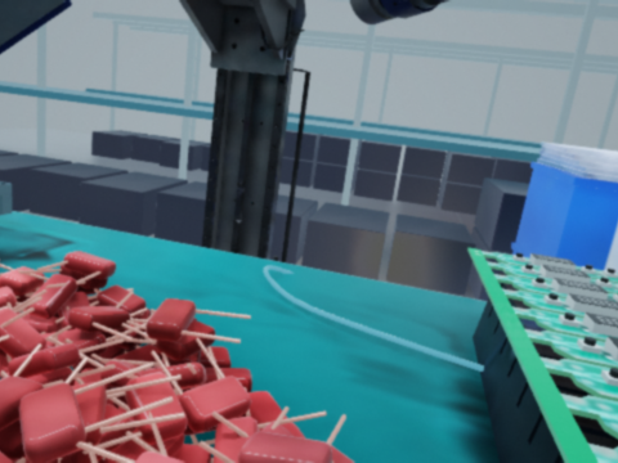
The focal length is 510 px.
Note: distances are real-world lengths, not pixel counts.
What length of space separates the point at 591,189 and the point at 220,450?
1.73 meters

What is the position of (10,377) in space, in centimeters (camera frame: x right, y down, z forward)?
(-6.4, 3.1, 10.3)

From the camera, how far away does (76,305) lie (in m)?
0.16

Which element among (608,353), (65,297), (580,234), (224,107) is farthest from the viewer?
(580,234)

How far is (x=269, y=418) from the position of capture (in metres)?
0.13

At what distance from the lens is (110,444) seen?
0.10 m

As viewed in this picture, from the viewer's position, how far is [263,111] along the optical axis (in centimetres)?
98.3

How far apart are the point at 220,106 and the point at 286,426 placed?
0.90 meters

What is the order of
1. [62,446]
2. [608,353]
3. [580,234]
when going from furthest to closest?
[580,234] → [608,353] → [62,446]

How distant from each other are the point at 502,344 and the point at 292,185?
0.90 metres

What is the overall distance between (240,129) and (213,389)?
0.92 meters

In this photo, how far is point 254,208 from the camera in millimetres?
1030

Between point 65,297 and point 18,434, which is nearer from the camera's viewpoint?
point 18,434

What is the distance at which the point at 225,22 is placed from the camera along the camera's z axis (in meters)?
0.89

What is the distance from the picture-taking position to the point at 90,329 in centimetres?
13.4

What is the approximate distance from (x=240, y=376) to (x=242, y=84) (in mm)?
907

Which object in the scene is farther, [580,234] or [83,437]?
[580,234]

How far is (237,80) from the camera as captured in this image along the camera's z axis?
0.98m

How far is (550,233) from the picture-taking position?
176.7 centimetres

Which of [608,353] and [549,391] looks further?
[608,353]

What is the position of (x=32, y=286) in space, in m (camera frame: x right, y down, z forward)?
(-0.098, 0.019, 0.172)

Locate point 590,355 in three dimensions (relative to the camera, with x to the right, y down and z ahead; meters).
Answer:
(0.069, 0.031, 0.130)

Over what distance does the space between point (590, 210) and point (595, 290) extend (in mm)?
1620
